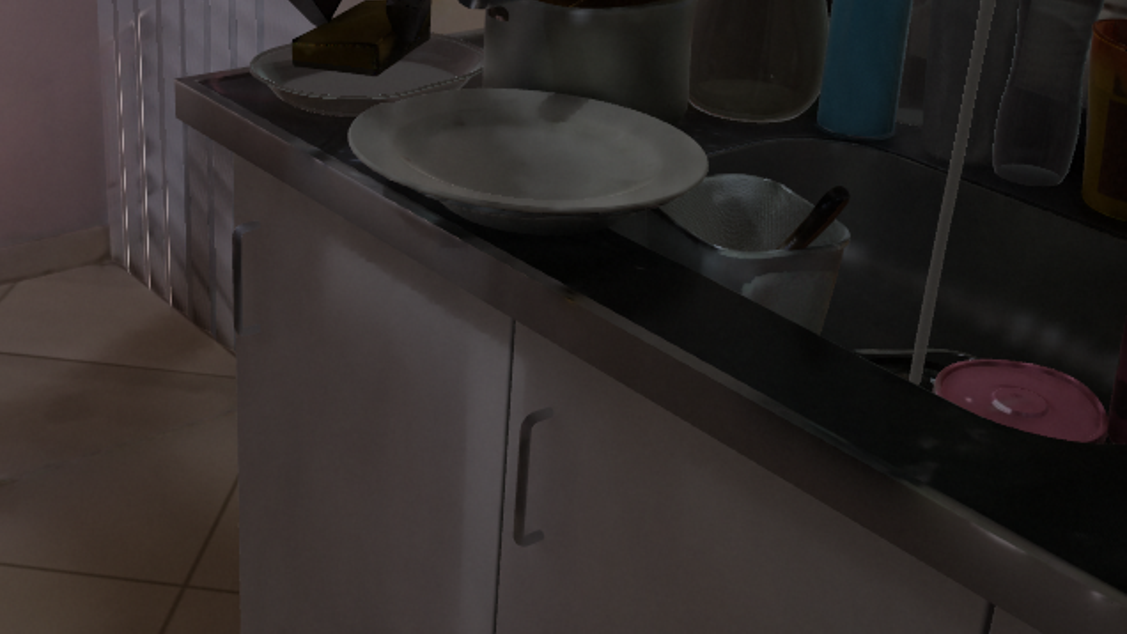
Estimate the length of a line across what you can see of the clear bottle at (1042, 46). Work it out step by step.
Actual span ≈ 5.2 cm
Edges: (1015, 41), (1087, 56)
Span in pixels = sqrt((1087 - 1015)^2 + (56 - 41)^2) = 74 px
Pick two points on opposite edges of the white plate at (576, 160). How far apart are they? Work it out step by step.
Actual span ≈ 25.4 cm
Edges: (347, 136), (708, 166)
Span in pixels = sqrt((708 - 347)^2 + (166 - 136)^2) = 362 px
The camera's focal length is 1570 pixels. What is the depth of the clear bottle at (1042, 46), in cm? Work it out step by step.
Distance from the camera = focal length * actual span / span in pixels = 1570 * 5.2 / 74 = 110.3 cm
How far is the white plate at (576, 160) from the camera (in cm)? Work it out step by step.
Distance from the camera = focal length * actual span / span in pixels = 1570 * 25.4 / 362 = 110.2 cm
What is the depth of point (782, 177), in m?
1.294
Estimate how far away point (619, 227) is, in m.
1.201
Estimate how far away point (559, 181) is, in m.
1.089
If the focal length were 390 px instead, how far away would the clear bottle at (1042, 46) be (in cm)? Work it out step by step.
Distance from the camera = focal length * actual span / span in pixels = 390 * 5.2 / 74 = 27.4 cm
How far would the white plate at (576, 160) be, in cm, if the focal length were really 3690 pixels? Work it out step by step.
Distance from the camera = focal length * actual span / span in pixels = 3690 * 25.4 / 362 = 258.9 cm
